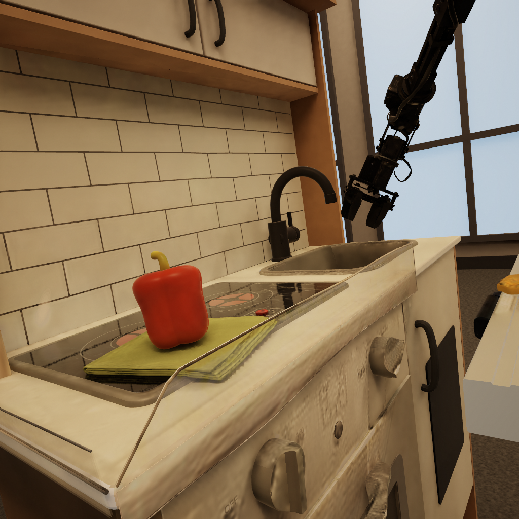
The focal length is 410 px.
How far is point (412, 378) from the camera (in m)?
0.481
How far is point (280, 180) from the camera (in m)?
0.673
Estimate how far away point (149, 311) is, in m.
0.280
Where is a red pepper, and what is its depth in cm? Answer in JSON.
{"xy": [170, 318], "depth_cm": 27.8}
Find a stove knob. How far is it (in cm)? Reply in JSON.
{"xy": [275, 489], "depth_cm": 23.5}
